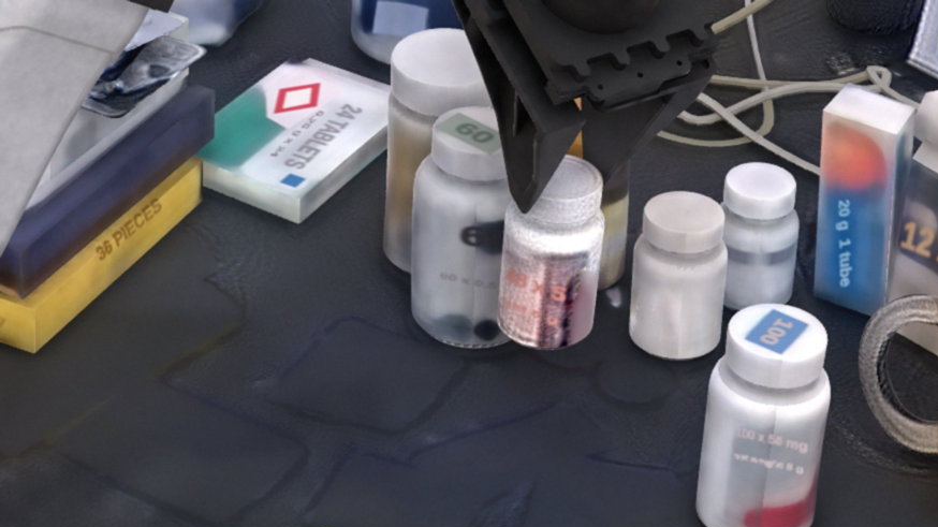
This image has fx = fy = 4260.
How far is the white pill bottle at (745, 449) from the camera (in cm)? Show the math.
Real size ≈ 4.9 cm
Edges: (702, 444), (819, 460)
Size in pixels = √((819 − 702)² + (460 − 444)²) = 118 px
Depth = focal length × real size / size in pixels = 4260 × 4.9 / 118 = 176.9 cm
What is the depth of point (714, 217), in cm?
185.3
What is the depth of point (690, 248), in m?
1.846
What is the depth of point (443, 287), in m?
1.858
